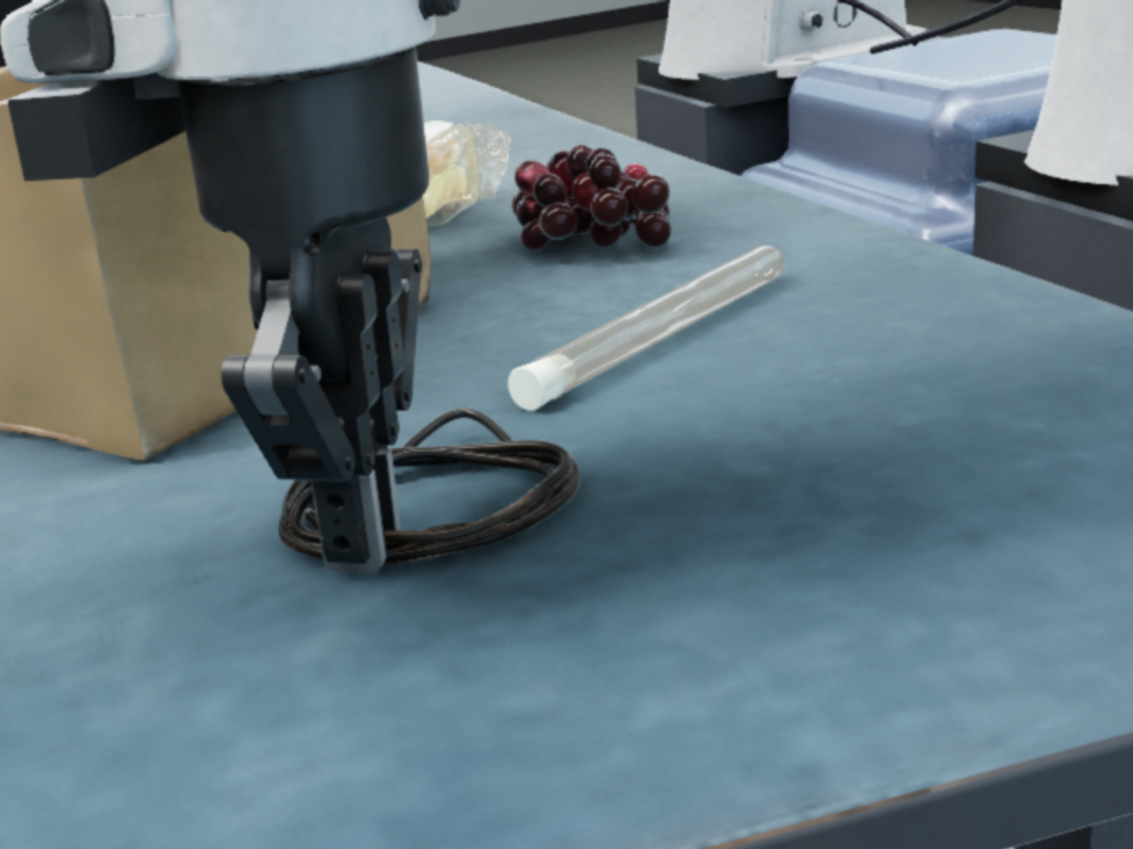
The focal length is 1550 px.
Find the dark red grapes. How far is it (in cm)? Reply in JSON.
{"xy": [564, 193], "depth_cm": 87.6}
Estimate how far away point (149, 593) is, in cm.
55.2
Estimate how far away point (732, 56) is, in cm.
124.9
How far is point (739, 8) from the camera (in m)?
1.24
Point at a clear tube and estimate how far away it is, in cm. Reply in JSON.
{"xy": [644, 321], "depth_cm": 70.7}
